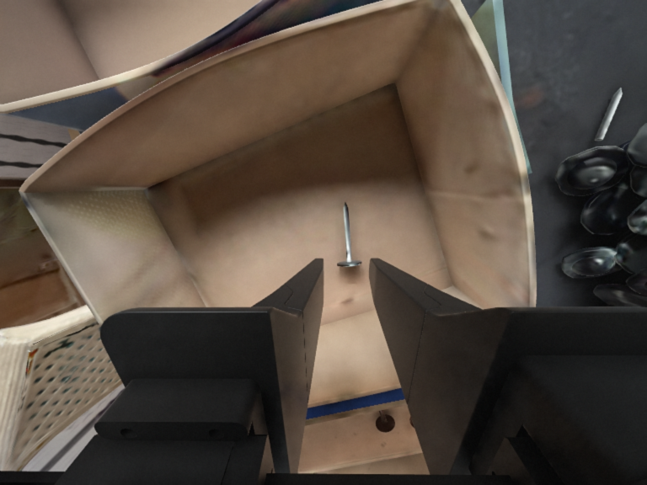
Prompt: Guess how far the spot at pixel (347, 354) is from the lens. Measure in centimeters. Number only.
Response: 13.1

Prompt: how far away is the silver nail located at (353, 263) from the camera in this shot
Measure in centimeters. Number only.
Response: 13.7

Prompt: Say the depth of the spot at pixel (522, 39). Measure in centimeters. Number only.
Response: 12.0

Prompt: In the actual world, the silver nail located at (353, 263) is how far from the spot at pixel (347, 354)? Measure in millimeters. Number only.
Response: 53

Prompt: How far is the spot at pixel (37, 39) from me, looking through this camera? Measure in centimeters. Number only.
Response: 10.7

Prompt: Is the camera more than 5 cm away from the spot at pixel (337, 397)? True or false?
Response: True

